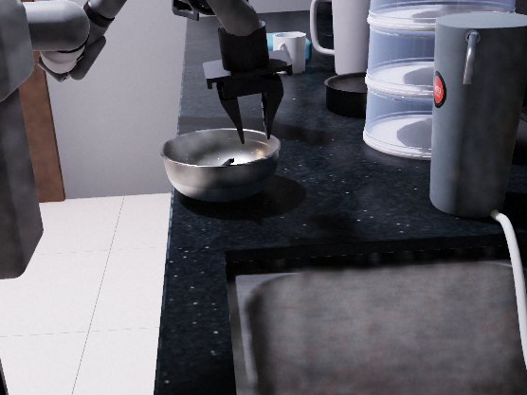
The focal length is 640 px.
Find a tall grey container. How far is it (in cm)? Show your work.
Pixel: (463, 104)
Edges: (480, 217), (487, 12)
Size in the image = √((487 - 480)² + (217 - 12)²) = 205 px
Actual size ≈ 26.2 cm
Depth = focal length × actual size / size in the image = 640 × 26.2 / 205 = 81.8 cm
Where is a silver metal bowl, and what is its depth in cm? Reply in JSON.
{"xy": [201, 164], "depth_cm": 103.8}
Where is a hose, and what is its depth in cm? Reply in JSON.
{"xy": [518, 278], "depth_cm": 77.2}
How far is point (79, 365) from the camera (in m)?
2.022
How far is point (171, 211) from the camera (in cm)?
93.4
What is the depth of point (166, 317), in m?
0.679
